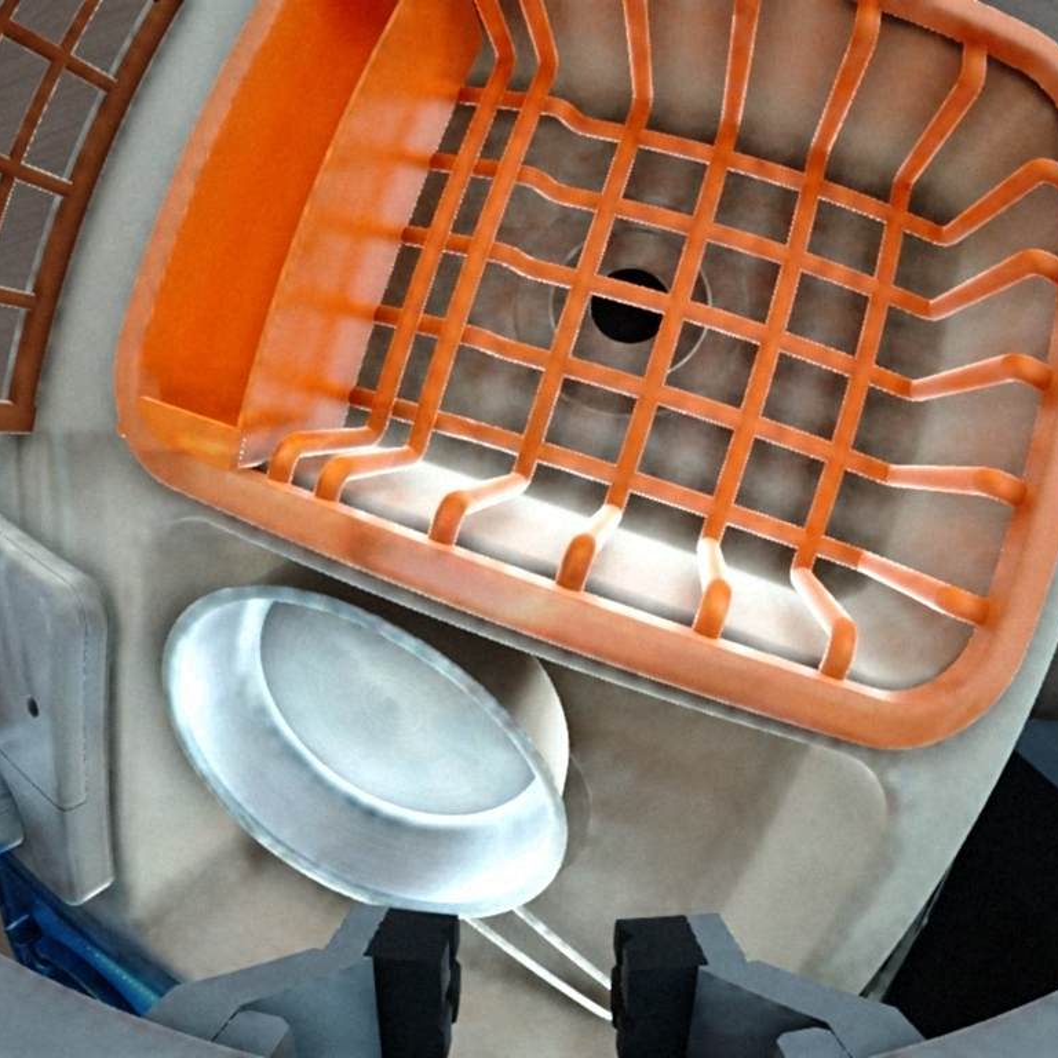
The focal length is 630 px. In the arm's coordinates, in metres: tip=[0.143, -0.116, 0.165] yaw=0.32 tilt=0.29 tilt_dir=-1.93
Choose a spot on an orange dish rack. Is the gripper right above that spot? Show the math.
Orange dish rack: at (283, 192)
Spot straight below the gripper: (597, 750)
Error right in the image ≈ -0.065 m
Error up in the image ≈ 0.128 m
Image right, in the arm's axes = (cos(yaw), sin(yaw)) = (cos(0.32), sin(0.32)) = (0.949, 0.315)
Image up, in the arm's axes = (-sin(yaw), cos(yaw)) = (-0.315, 0.949)
Move = error right · image right + error up · image up = -0.065 · (0.949, 0.315) + 0.128 · (-0.315, 0.949) = (-0.102, 0.101) m
New position = tip + move = (0.143, -0.116) + (-0.102, 0.101) = (0.041, -0.015) m
Distance to move = √((-0.102)² + 0.101²) = 0.144 m
Lined up (within 0.02 m)? 0.144 ≥ 0.02, so no
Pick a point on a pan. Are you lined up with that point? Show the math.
Pan: at (453, 762)
Spot straight below the gripper: (597, 750)
Error right in the image ≈ -0.035 m
Error up in the image ≈ -0.003 m
Image right, in the arm's axes = (cos(yaw), sin(yaw)) = (cos(0.32), sin(0.32)) = (0.949, 0.315)
Image up, in the arm's axes = (-sin(yaw), cos(yaw)) = (-0.315, 0.949)
Move = error right · image right + error up · image up = -0.035 · (0.949, 0.315) + (-0.003) · (-0.315, 0.949) = (-0.032, -0.014) m
New position = tip + move = (0.143, -0.116) + (-0.032, -0.014) = (0.111, -0.130) m
Distance to move = √((-0.032)² + (-0.014)²) = 0.035 m
Lined up (within 0.02 m)? 0.035 ≥ 0.02, so no
